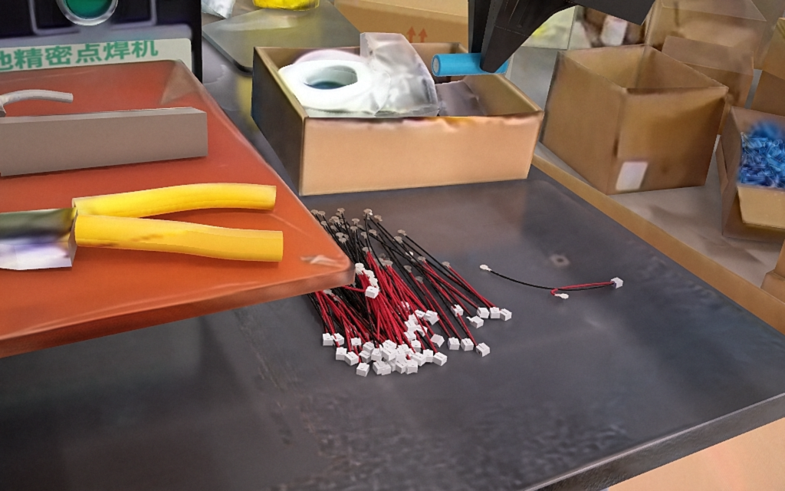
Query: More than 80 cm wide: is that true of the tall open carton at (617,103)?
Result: no
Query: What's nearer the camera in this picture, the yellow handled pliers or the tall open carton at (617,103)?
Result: the yellow handled pliers
